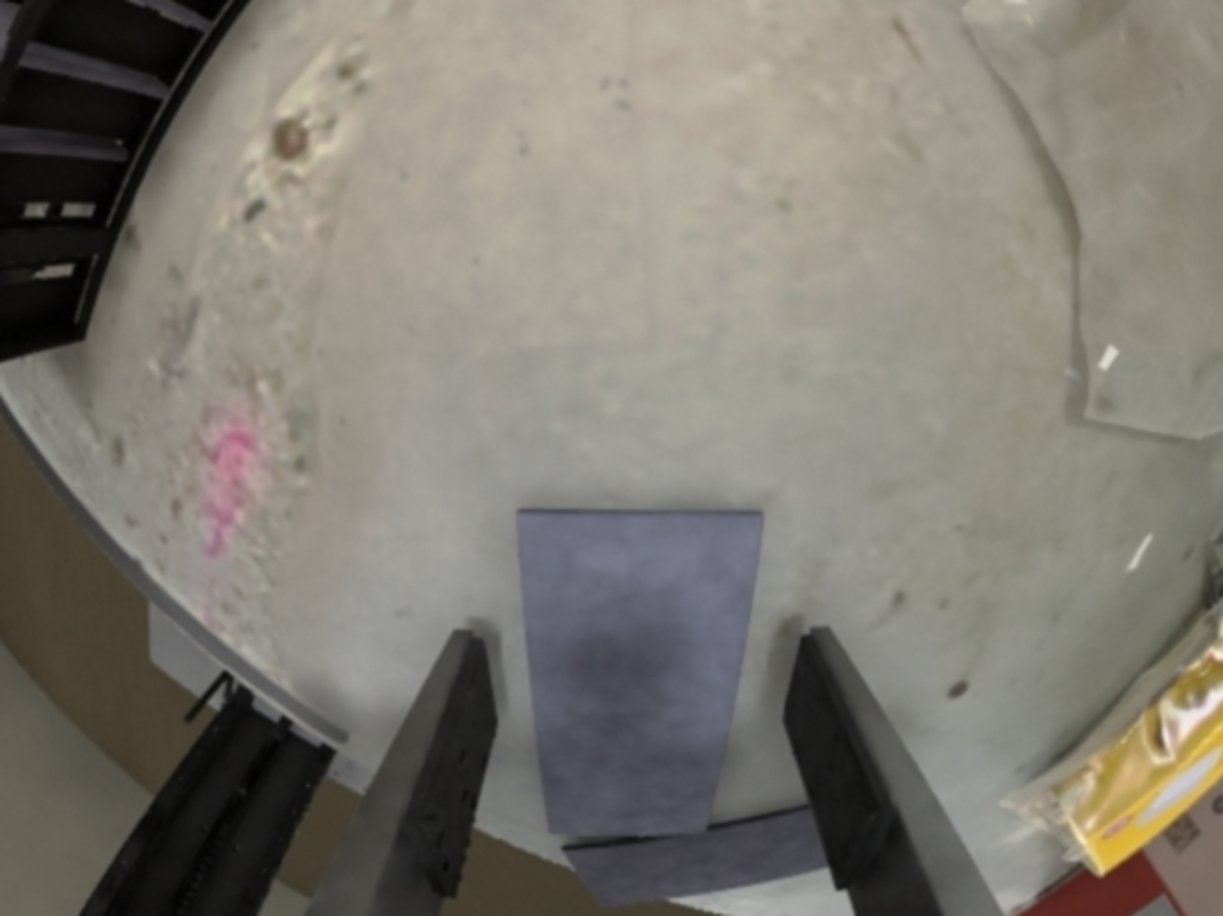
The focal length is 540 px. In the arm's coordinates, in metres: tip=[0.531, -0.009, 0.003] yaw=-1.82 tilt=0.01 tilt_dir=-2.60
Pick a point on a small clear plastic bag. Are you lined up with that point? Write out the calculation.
Small clear plastic bag: at (1217, 585)
Going straight down, the gripper lands at: (640, 654)
Offset right in the image ≈ 0.218 m
Offset up in the image ≈ -0.004 m
Image right, in the arm's axes = (cos(yaw), sin(yaw)) = (cos(-1.82), sin(-1.82)) = (-0.247, -0.969)
Image up, in the arm's axes = (-sin(yaw), cos(yaw)) = (0.969, -0.247)
Move = offset right · image right + offset up · image up = 0.218 · (-0.247, -0.969) + (-0.004) · (0.969, -0.247) = (-0.058, -0.210) m
Goal = tip + move = (0.531, -0.009) + (-0.058, -0.210) = (0.473, -0.219) m
Distance to move = √((-0.058)² + (-0.210)²) = 0.218 m
Lined up (within 0.02 m)? 0.218 ≥ 0.02, so no
